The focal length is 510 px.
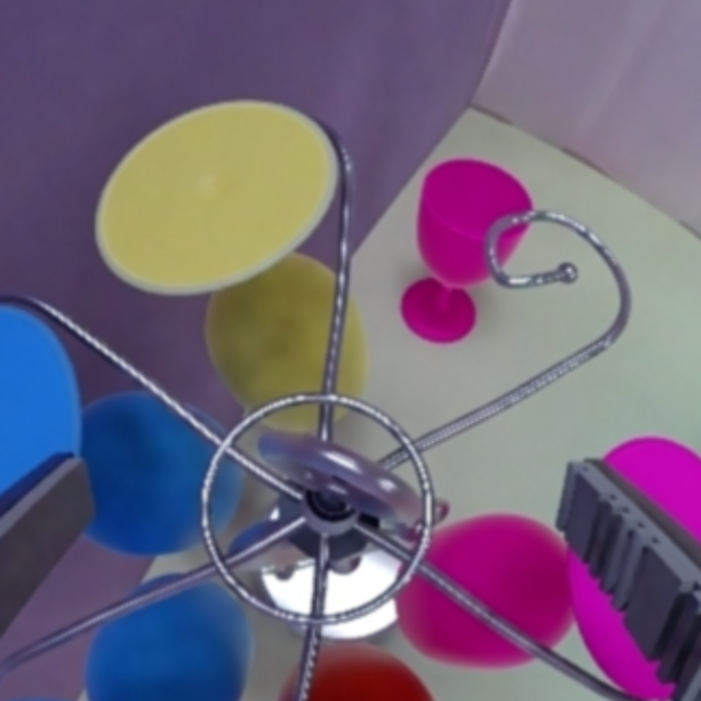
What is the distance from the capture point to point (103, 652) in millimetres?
161

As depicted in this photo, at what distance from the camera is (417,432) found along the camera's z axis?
1.469 feet

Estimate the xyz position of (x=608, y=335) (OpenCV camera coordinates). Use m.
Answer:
(0.075, -0.008, 0.138)

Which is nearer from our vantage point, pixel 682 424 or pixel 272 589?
pixel 272 589

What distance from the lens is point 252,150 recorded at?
0.492ft

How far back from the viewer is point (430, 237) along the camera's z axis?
0.362 meters

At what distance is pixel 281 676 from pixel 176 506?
0.261 meters

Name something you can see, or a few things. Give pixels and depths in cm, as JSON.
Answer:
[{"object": "silver metal wine glass rack", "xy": [309, 584], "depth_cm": 37.2}, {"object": "yellow wine glass", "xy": [244, 202], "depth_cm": 14.3}, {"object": "pink wine glass", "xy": [450, 252], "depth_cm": 35.9}]

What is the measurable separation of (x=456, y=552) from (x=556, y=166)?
57.1cm

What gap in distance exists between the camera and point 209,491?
114 millimetres

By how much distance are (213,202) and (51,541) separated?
110mm

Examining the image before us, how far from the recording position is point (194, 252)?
13.7 cm

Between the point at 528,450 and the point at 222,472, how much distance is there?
1.030 feet

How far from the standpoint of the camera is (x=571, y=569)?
0.106 meters

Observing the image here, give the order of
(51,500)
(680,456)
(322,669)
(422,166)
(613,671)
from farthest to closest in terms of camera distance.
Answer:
(422,166) > (322,669) > (680,456) > (613,671) > (51,500)

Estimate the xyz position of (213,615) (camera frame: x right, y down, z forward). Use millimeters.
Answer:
(-63, 118, 203)

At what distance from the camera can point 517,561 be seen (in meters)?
0.175

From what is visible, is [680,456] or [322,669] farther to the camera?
[322,669]
